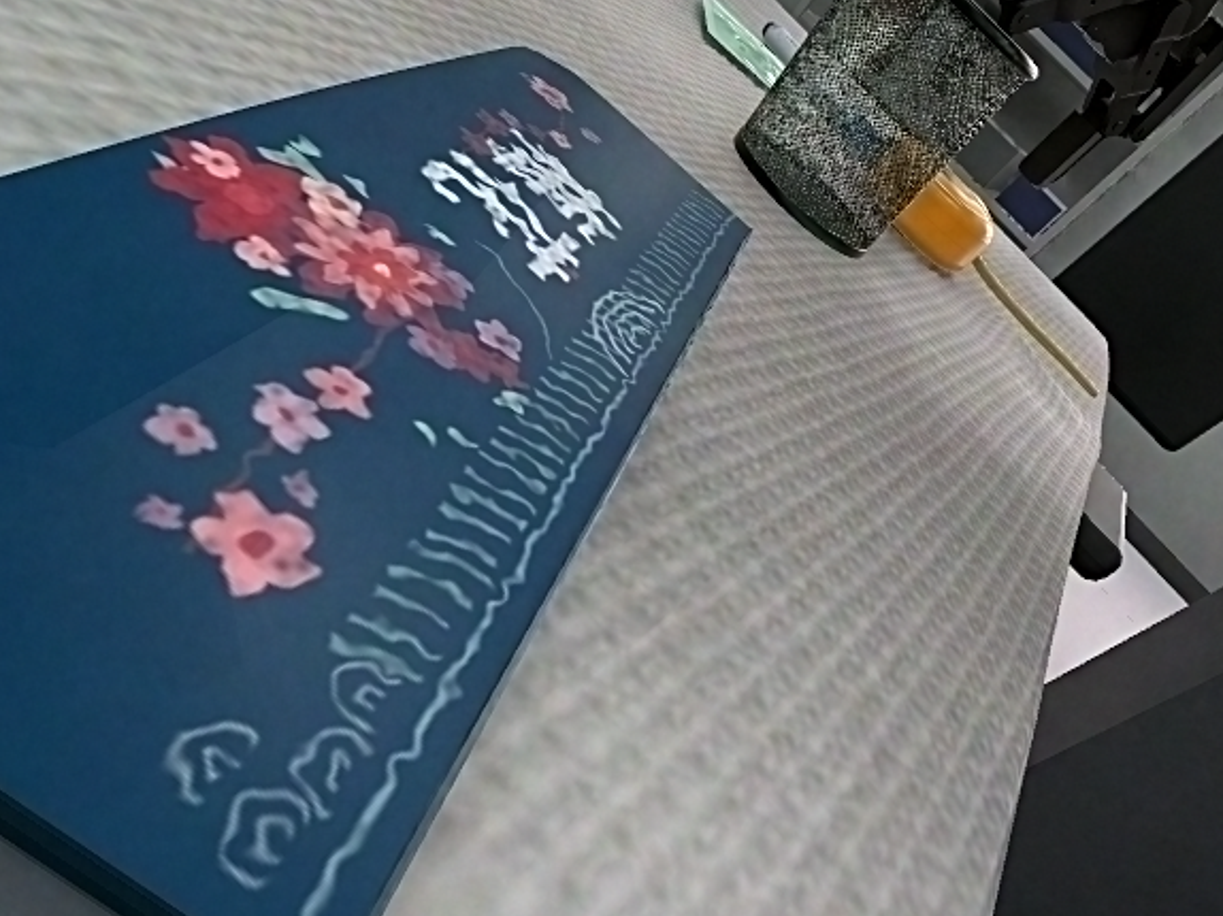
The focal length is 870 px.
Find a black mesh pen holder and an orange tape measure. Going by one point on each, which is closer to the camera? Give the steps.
Black mesh pen holder: at (761, 167), depth ~ 36.3 cm
Orange tape measure: at (949, 211), depth ~ 45.6 cm
Depths: 36.3 < 45.6
Answer: black mesh pen holder
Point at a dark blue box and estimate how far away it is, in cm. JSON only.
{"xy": [54, 616], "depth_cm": 4.9}
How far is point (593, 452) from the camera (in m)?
0.093
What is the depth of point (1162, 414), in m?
1.617
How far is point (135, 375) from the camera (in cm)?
6.3
